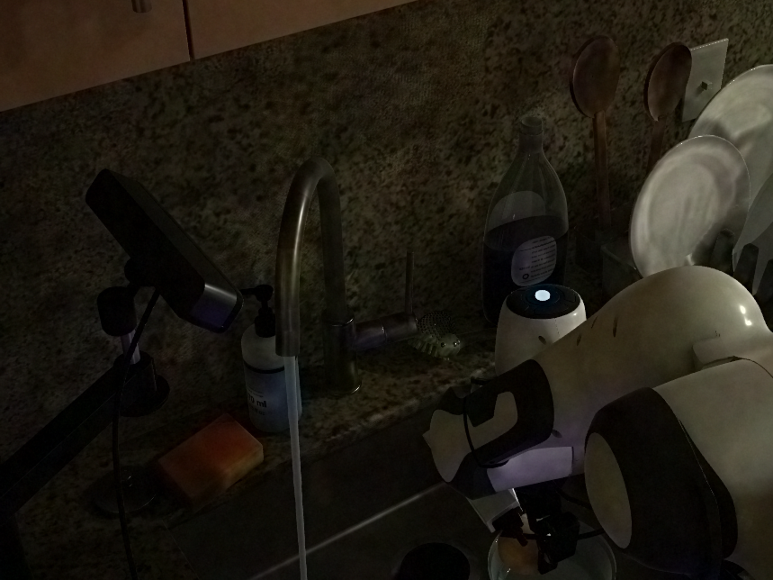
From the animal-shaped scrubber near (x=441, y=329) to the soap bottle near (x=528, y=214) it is 0.17 metres.
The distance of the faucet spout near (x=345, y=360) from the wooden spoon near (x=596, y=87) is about 0.43 metres.
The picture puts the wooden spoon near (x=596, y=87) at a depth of 1.43 metres.
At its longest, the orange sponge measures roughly 0.10 metres.
